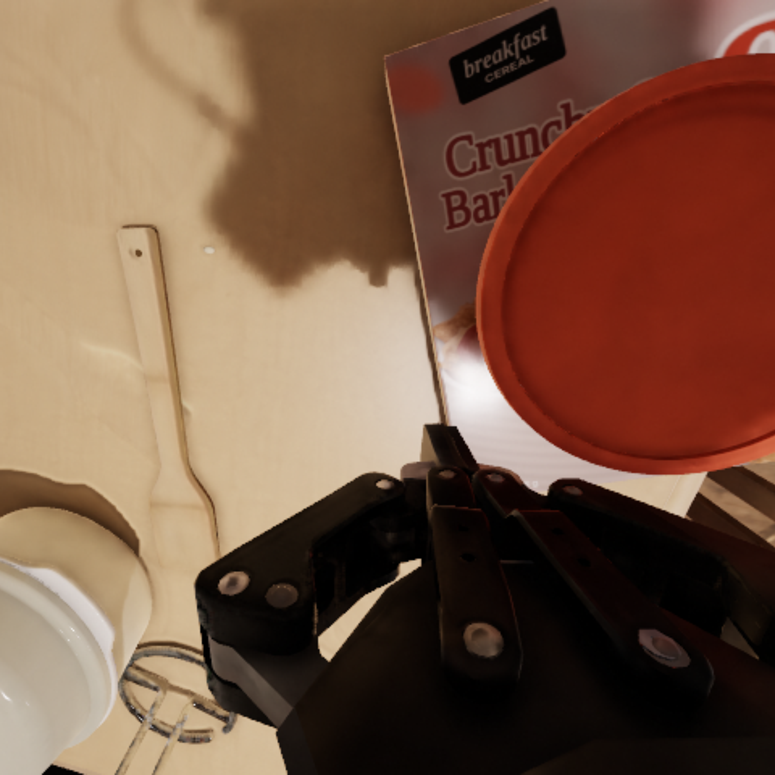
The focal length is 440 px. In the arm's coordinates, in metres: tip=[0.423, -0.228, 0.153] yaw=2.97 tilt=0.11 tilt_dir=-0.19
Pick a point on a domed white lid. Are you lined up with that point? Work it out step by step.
Domed white lid: at (16, 669)
Going straight down, the gripper lands at: (420, 347)
Error right in the image ≈ -0.264 m
Error up in the image ≈ -0.200 m
Image right, in the arm's axes = (cos(yaw), sin(yaw)) = (cos(2.97), sin(2.97)) = (-0.985, 0.171)
Image up, in the arm's axes = (-sin(yaw), cos(yaw)) = (-0.171, -0.985)
Move = error right × image right + error up × image up = -0.264 × (-0.985, 0.171) + (-0.200) × (-0.171, -0.985) = (0.294, 0.152) m
Target = tip + move = (0.423, -0.228) + (0.294, 0.152) = (0.717, -0.076) m
Length of the move = √(0.294² + 0.152²) = 0.331 m
Lined up (within 0.02 m)? 0.331 ≥ 0.02, so no
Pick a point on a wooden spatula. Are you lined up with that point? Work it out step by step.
Wooden spatula: at (188, 502)
Going straight down, the gripper lands at: (420, 347)
Error right in the image ≈ -0.192 m
Error up in the image ≈ -0.142 m
Image right, in the arm's axes = (cos(yaw), sin(yaw)) = (cos(2.97), sin(2.97)) = (-0.985, 0.171)
Image up, in the arm's axes = (-sin(yaw), cos(yaw)) = (-0.171, -0.985)
Move = error right × image right + error up × image up = -0.192 × (-0.985, 0.171) + (-0.142) × (-0.171, -0.985) = (0.213, 0.107) m
Target = tip + move = (0.423, -0.228) + (0.213, 0.107) = (0.636, -0.121) m
Length of the move = √(0.213² + 0.107²) = 0.238 m
Lined up (within 0.02 m)? 0.238 ≥ 0.02, so no
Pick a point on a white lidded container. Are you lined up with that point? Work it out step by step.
White lidded container: at (118, 609)
Going straight down, the gripper lands at: (420, 347)
Error right in the image ≈ -0.242 m
Error up in the image ≈ -0.222 m
Image right, in the arm's axes = (cos(yaw), sin(yaw)) = (cos(2.97), sin(2.97)) = (-0.985, 0.171)
Image up, in the arm's axes = (-sin(yaw), cos(yaw)) = (-0.171, -0.985)
Move = error right × image right + error up × image up = -0.242 × (-0.985, 0.171) + (-0.222) × (-0.171, -0.985) = (0.276, 0.177) m
Target = tip + move = (0.423, -0.228) + (0.276, 0.177) = (0.699, -0.051) m
Length of the move = √(0.276² + 0.177²) = 0.328 m
Lined up (within 0.02 m)? 0.328 ≥ 0.02, so no
